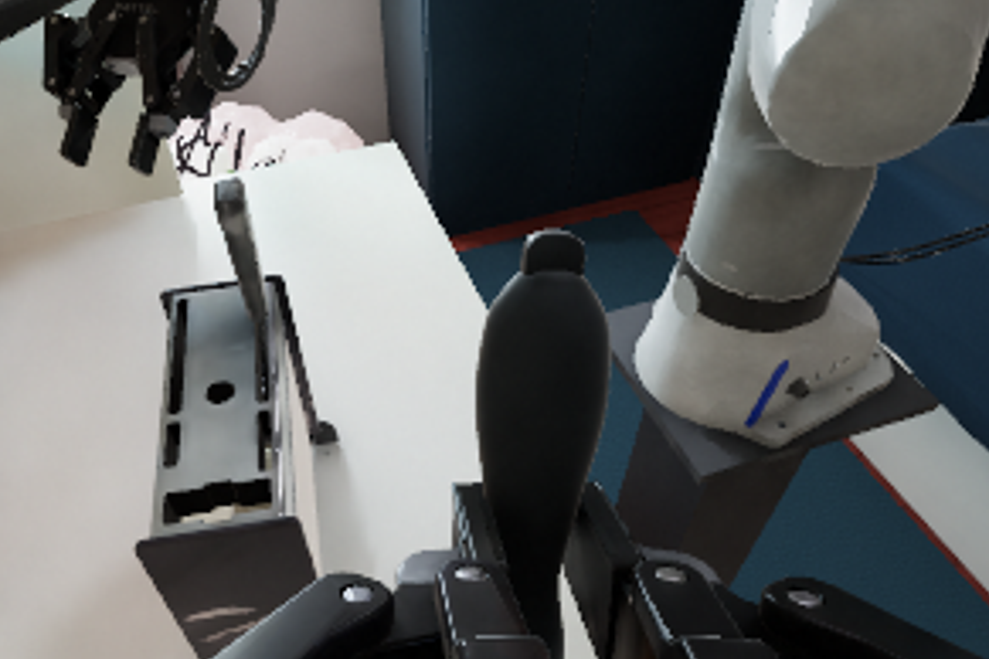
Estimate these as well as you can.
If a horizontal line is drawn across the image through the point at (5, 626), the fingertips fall above it.
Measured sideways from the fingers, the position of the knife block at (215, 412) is 137 millimetres left.
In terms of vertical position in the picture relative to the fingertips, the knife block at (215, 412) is further up.
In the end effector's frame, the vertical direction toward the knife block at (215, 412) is down.
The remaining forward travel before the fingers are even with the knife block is 281 millimetres.
